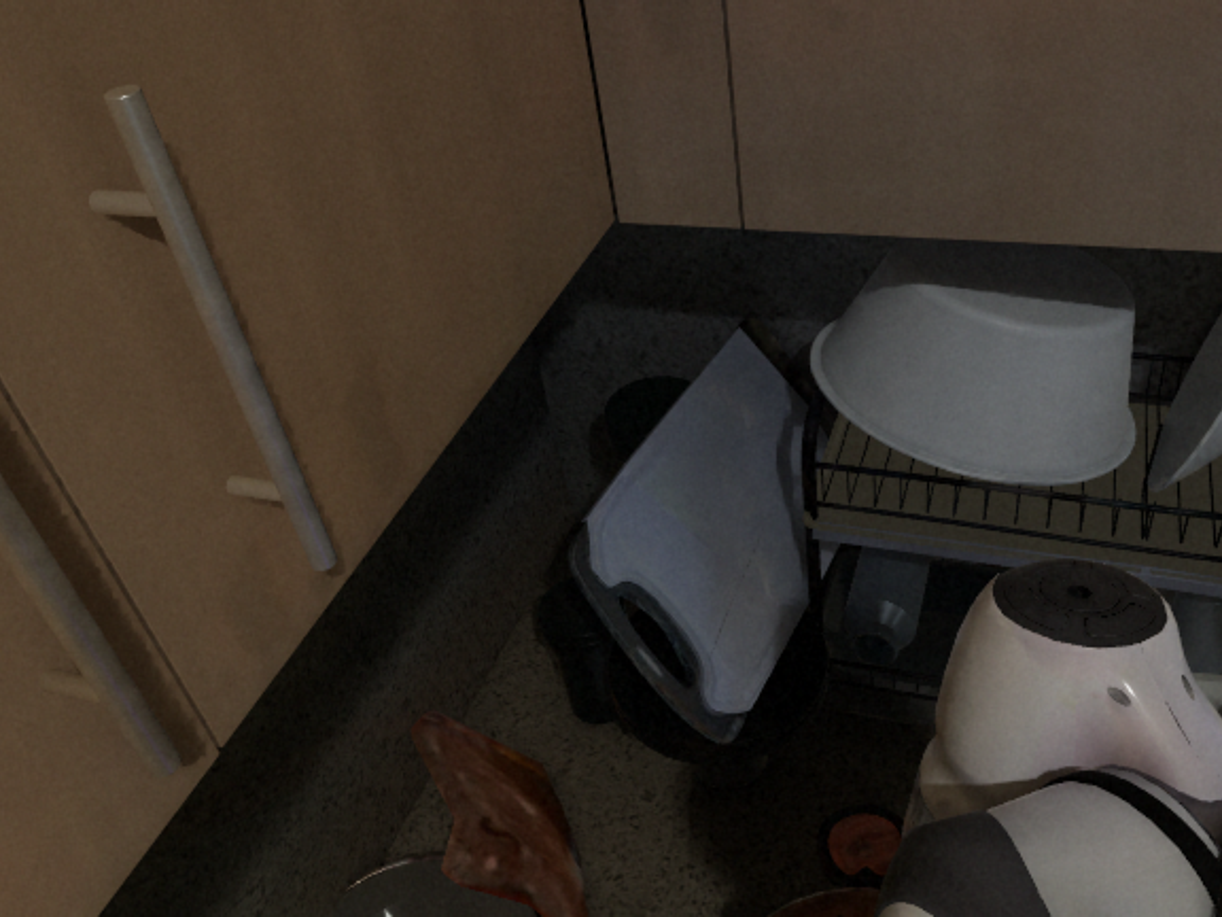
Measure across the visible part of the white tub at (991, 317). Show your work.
Physical span ≈ 27.1 cm
Opposite edges: (810, 353), (1130, 369)
Apparent span = √((1130 - 810)² + (369 - 353)²) = 320 px
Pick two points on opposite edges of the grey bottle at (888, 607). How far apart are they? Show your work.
Physical span ≈ 6.6 cm
Opposite edges: (848, 599), (918, 614)
Apparent span = √((918 - 848)² + (614 - 599)²) = 72 px
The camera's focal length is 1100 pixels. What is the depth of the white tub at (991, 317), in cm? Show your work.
Depth = focal length · physical span / apparent span = 1100 · 27.1 / 320 = 93.2 cm
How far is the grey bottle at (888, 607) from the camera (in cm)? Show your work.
Depth = focal length · physical span / apparent span = 1100 · 6.6 / 72 = 100.8 cm
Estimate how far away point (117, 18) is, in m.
0.367
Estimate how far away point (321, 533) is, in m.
0.445
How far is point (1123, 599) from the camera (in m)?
0.450
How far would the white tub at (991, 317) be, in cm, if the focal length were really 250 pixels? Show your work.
Depth = focal length · physical span / apparent span = 250 · 27.1 / 320 = 21.2 cm
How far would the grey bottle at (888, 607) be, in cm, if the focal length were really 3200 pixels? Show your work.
Depth = focal length · physical span / apparent span = 3200 · 6.6 / 72 = 293.3 cm
